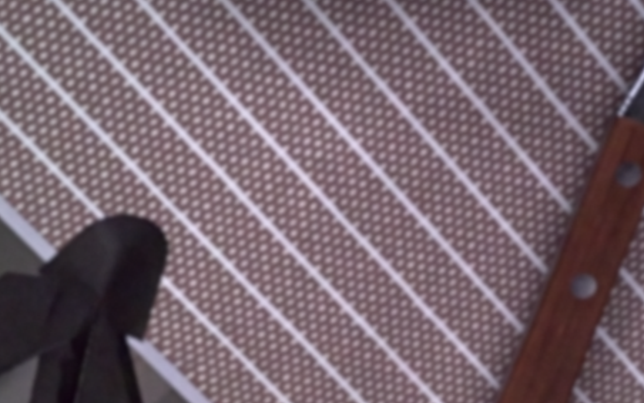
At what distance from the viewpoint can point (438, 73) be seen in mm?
245

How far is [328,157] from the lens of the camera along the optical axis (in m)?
0.251

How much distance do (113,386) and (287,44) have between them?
142 millimetres

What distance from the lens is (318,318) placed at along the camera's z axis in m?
0.261

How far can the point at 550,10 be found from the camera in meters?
0.240

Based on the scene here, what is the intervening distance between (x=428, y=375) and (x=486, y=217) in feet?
0.129

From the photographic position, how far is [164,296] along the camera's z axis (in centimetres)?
26.1

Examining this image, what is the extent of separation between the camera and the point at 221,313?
0.262 m

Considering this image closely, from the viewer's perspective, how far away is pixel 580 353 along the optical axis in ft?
0.822

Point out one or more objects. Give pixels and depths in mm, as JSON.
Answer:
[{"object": "fork", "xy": [601, 231], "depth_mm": 243}]

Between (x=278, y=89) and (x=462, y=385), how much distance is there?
0.258 feet

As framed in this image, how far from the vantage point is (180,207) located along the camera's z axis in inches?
10.06

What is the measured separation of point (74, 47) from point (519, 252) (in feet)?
0.340

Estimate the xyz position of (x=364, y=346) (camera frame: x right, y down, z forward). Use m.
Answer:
(0.009, 0.033, 0.262)

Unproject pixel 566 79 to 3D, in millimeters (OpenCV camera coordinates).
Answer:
(51, -26, 244)
